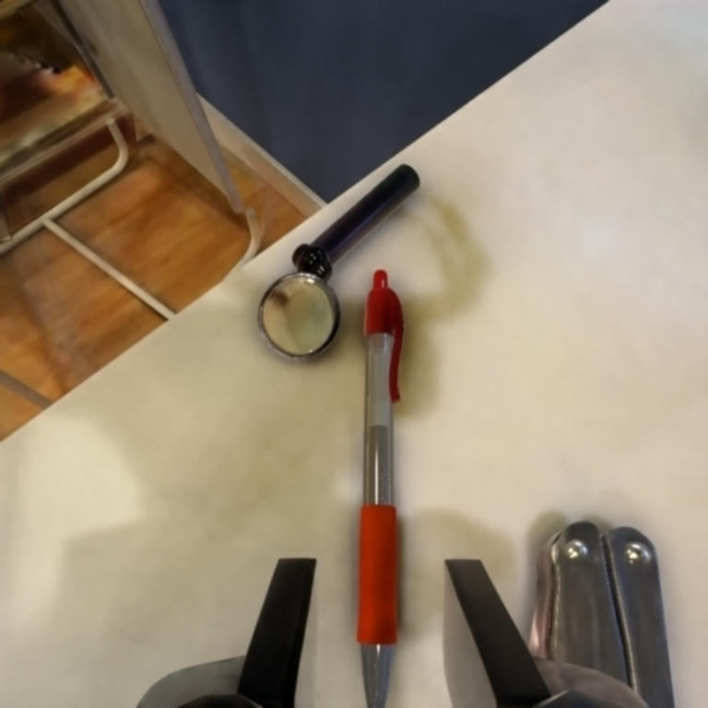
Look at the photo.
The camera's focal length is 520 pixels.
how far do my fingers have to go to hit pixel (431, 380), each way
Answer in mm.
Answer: 24 to the right / 35 up / 96 forward
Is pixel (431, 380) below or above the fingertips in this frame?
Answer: above
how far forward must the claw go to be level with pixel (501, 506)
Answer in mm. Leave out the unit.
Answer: 77
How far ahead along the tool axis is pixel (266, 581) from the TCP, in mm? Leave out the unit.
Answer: 65
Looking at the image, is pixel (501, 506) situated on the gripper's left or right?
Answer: right
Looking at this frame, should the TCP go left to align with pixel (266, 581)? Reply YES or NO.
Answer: YES
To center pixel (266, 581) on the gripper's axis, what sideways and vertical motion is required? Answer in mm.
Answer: 32 to the left / 25 down
